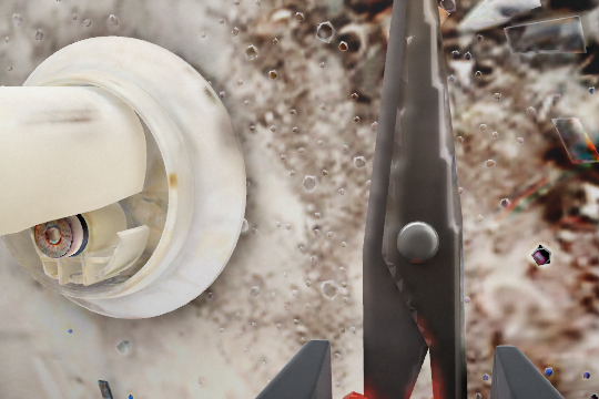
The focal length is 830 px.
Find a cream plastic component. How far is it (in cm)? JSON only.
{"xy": [105, 157], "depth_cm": 18.6}
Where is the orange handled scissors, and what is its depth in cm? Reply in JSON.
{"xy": [424, 245], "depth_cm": 11.0}
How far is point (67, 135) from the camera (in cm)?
17.4
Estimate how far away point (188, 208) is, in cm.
19.5
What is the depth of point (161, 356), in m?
0.224
